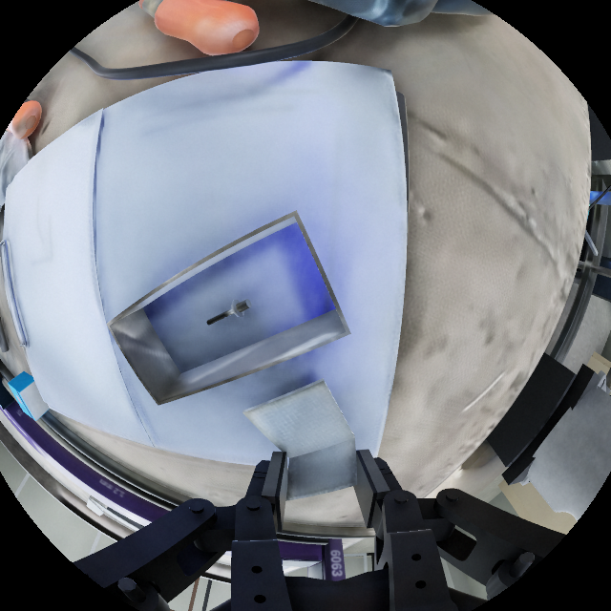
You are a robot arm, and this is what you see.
**Could you check which is nearer to the camera, the black cable at 286,53 or the small bent plate at 316,471?**
The black cable.

**From the loose rivet at 239,306, how far is the black cable at 286,53 in cm?**
10.2 centimeters.

**Estimate depth: the black rail at 99,460. Use cm.**
14.5 centimeters.

**In terms of distance from the camera, does the metal tube offcut at 306,336 exceed the point at 507,424? (yes/no)**
No.

**Could you work out the distance between the metal tube offcut at 306,336 and the small bent plate at 316,471 in cm?**
7.3 centimeters.

**Say the depth of the point at 120,213. Use cm.**
8.4 centimeters.

**Is distance camera to the point at 220,149 smaller than 16 centimeters? (yes/no)**
Yes.

**I need to know which of the point at 243,363 and the point at 241,446 is farther from the camera.**
The point at 241,446.

